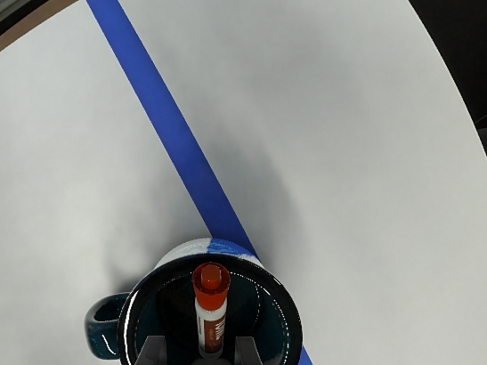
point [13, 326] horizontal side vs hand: left
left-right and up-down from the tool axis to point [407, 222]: right by 17.0cm and up by 4.1cm
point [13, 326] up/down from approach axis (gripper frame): down by 5.2cm
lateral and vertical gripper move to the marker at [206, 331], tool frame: right by 0.2cm and down by 1.7cm
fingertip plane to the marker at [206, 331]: 7.0cm
